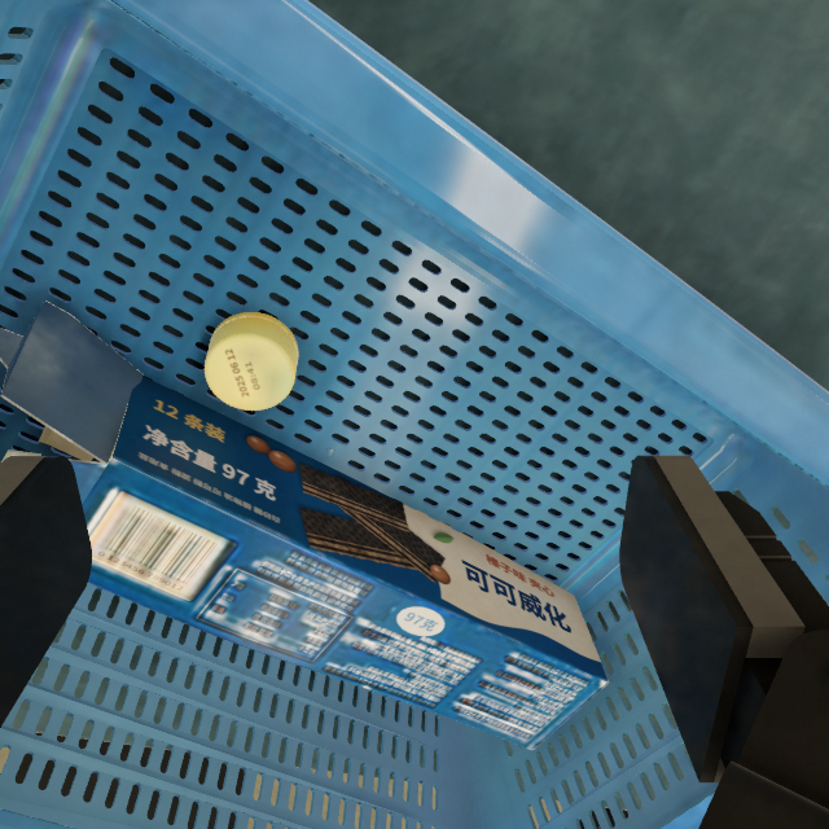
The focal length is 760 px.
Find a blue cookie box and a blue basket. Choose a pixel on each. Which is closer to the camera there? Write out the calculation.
Blue cookie box: pixel (354, 557), depth ≈ 26.3 cm
Blue basket: pixel (325, 87), depth ≈ 12.7 cm
Compare the depths: 12.7 < 26.3
Closer to the camera: blue basket
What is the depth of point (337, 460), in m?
0.295
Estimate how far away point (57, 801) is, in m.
0.255
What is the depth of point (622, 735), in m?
0.308
